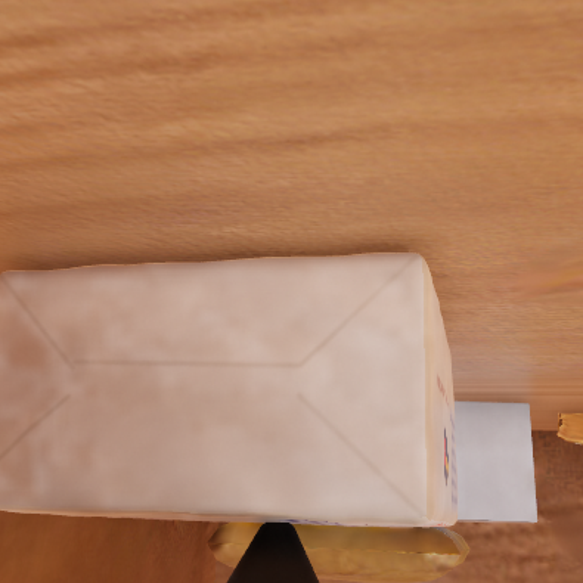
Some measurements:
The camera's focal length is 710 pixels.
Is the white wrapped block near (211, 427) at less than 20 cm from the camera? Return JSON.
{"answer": true}

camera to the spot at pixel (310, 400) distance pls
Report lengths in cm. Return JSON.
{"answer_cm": 9.7}

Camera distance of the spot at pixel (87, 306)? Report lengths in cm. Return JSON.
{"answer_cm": 11.1}

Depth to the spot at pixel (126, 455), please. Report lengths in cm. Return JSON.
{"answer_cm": 10.2}

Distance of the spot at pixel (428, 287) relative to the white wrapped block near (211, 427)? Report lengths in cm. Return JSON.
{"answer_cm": 3.6}

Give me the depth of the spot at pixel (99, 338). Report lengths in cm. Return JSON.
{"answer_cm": 10.9}

